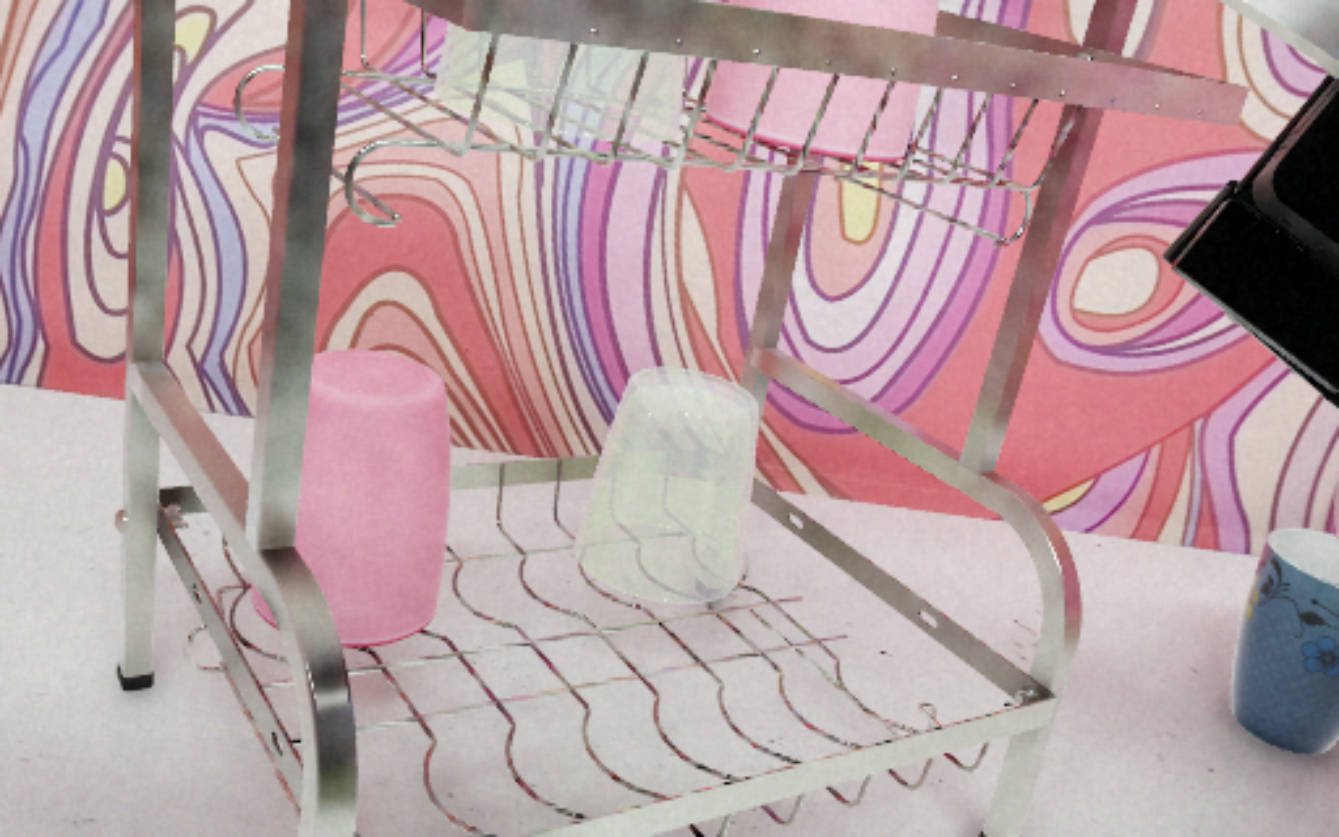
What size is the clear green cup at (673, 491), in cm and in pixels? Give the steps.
Actual span ≈ 11.1 cm
Edge pixels: (647, 598), (703, 374)
Apparent span = sqrt((703 - 647)^2 + (598 - 374)^2) = 231 px
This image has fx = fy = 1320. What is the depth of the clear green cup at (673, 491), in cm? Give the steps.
Depth = focal length * actual span / apparent span = 1320 * 11.1 / 231 = 63.4 cm
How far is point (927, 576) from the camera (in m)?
0.818
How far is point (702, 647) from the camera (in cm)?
68.5
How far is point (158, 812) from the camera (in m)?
0.495
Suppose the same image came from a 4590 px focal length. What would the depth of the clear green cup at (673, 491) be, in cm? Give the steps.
Depth = focal length * actual span / apparent span = 4590 * 11.1 / 231 = 220.6 cm
